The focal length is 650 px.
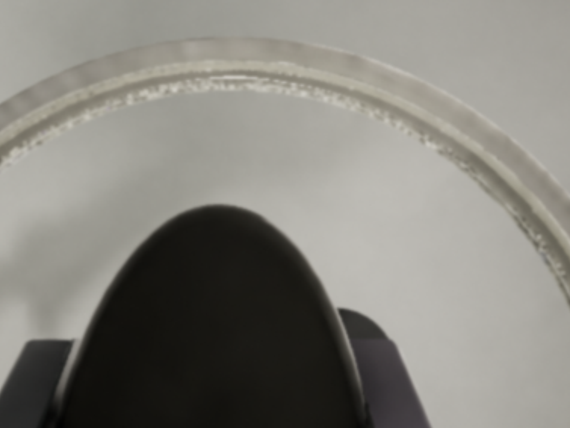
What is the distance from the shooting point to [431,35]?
0.30 m

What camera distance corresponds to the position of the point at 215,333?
2.62 inches

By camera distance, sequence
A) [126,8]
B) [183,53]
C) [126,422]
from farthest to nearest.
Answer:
[126,8] → [183,53] → [126,422]

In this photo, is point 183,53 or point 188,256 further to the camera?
point 183,53

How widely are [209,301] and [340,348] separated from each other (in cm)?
1.5

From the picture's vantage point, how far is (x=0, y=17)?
277 millimetres

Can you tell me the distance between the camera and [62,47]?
0.28 meters

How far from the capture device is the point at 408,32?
0.974 feet

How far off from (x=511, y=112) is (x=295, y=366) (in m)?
0.25

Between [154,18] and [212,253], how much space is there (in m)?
0.24

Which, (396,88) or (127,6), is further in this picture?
(127,6)

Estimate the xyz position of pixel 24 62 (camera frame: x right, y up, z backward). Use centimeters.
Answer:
(-11.1, 6.5, -27.2)

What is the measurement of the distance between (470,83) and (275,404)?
0.833ft

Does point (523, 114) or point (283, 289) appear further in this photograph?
point (523, 114)

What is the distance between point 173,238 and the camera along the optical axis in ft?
0.23

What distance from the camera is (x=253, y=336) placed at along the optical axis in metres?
0.07

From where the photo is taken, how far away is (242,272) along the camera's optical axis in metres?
0.07

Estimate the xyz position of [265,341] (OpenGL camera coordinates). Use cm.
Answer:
(-0.2, -1.3, -6.7)

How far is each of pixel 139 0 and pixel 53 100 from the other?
0.606 feet

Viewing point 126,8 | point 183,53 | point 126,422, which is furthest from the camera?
point 126,8

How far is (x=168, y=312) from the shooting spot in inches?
2.64

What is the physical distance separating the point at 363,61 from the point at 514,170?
3.3 centimetres

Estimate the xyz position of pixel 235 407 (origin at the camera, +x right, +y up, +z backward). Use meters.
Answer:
(-0.005, -0.020, -0.065)
